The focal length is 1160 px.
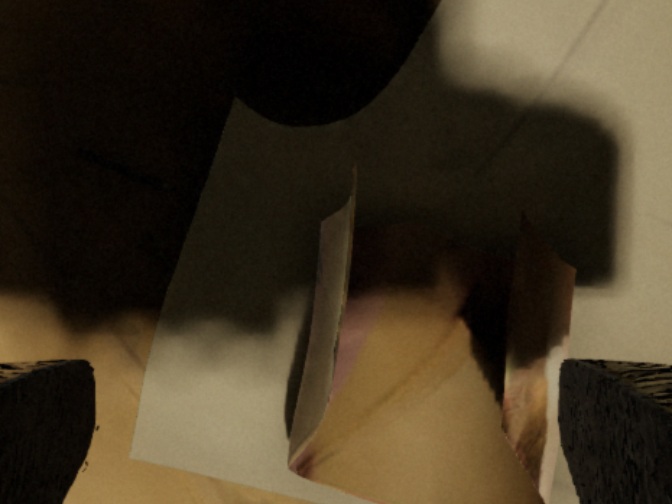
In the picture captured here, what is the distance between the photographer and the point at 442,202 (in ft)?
0.684

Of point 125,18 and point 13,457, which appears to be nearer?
point 13,457

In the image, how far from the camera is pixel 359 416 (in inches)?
8.38

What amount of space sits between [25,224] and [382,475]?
0.262 ft

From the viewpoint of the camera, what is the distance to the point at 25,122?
205 mm

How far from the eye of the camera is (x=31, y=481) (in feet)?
0.441

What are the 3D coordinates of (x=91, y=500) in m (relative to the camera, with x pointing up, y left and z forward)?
(-0.047, 0.046, 0.222)

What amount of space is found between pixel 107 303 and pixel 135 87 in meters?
0.040

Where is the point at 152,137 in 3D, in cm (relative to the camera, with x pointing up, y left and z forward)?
(2.0, 3.2, 20.6)

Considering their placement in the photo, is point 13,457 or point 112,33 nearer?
point 13,457

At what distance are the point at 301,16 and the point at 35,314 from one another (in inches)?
2.84

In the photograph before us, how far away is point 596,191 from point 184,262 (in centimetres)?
7.5

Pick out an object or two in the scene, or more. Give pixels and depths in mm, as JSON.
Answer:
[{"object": "curled beige paper strip", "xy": [450, 340], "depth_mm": 211}]

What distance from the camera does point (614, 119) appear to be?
0.206 meters

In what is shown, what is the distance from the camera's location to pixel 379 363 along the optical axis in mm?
211

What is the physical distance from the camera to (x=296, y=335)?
0.700 feet

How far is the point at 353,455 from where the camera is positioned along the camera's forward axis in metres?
0.215
